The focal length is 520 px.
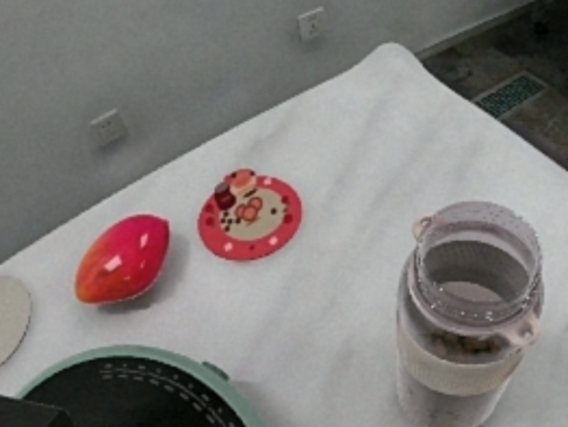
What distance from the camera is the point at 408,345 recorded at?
279mm

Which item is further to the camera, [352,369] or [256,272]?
[256,272]

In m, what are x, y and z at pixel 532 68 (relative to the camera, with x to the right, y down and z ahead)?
(0.920, -0.561, 1.771)

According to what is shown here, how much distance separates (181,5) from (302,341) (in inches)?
42.44

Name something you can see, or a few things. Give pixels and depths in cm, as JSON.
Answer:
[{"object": "clear bottle", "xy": [452, 304], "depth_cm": 23.1}, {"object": "red round coaster", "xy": [246, 230], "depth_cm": 52.9}]

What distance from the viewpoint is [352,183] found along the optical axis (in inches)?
21.70

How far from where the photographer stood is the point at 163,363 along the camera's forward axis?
374 millimetres

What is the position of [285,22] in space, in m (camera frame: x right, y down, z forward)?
(-0.011, -0.555, 1.471)

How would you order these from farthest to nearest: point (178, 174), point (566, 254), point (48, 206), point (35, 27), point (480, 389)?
point (48, 206) > point (35, 27) > point (178, 174) > point (566, 254) > point (480, 389)

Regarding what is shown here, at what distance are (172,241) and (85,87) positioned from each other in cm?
89.0

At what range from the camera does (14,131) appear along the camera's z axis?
1210 millimetres

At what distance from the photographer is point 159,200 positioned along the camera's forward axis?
0.584m

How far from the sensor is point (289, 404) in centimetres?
40.9

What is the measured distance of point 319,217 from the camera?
528mm

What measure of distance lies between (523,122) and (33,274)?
60.54 inches

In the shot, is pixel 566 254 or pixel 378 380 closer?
pixel 378 380

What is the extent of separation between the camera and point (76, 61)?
3.946ft

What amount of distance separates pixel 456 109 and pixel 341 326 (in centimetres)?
31.6
